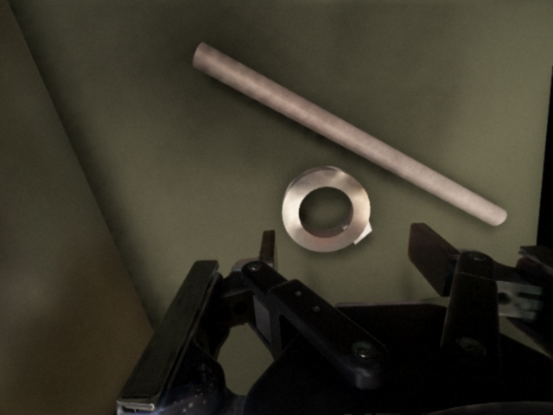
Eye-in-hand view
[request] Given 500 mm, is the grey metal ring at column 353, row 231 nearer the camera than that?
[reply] yep
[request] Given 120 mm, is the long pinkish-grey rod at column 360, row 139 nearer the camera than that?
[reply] nope
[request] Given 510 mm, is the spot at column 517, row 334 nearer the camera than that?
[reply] yep
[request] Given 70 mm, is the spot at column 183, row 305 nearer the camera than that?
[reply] nope
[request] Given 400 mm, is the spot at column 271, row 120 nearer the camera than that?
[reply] yep
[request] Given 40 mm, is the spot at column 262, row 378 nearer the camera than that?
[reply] nope
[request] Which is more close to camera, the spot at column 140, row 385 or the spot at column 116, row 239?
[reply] the spot at column 140, row 385
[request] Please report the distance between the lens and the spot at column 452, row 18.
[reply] approximately 189 mm
